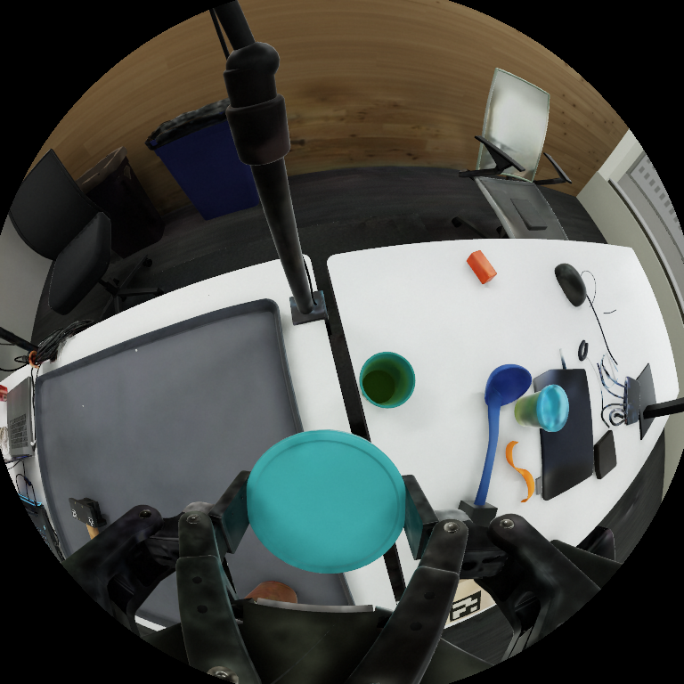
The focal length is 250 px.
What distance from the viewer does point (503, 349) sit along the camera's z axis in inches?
14.54

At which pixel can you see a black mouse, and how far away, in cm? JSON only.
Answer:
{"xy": [572, 284], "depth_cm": 38.5}

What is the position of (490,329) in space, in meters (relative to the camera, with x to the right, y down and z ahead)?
(0.260, -0.021, 0.380)

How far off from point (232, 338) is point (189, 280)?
1222 millimetres

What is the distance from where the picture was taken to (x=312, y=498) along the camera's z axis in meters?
0.09

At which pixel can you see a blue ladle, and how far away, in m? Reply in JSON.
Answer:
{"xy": [507, 386], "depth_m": 0.330}

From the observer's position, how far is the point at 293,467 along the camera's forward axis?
94 millimetres

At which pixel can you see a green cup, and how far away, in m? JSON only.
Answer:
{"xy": [379, 384], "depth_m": 0.348}

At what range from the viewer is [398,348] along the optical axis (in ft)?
1.21

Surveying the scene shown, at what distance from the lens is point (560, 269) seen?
40.8 cm

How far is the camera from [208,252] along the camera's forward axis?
131.6 cm

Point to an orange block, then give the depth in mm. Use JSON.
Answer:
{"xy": [483, 266], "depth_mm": 385}

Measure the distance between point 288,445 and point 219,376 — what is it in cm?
29.2

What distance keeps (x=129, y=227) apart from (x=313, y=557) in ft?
6.51

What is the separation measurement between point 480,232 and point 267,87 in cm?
156.3

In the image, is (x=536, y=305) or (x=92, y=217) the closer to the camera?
(x=536, y=305)

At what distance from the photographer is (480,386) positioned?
350 millimetres

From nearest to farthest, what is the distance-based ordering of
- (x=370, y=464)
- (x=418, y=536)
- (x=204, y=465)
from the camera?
(x=418, y=536)
(x=370, y=464)
(x=204, y=465)

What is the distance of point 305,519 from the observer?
8.6 cm

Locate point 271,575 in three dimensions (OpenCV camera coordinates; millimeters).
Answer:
(-108, 358, 245)

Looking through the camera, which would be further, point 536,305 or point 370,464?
point 536,305
